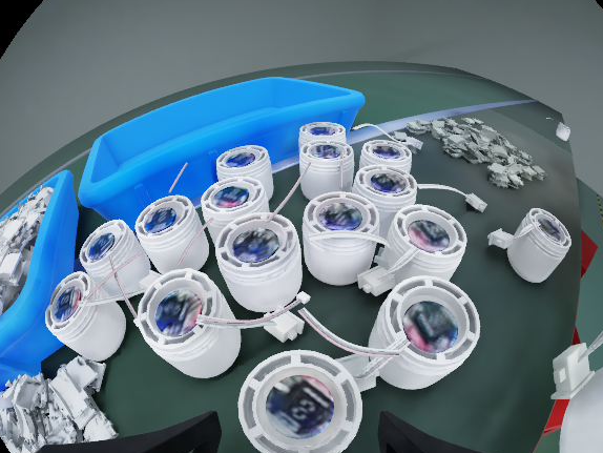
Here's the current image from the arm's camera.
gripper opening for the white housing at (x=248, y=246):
0.05 m
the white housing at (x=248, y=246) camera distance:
0.15 m
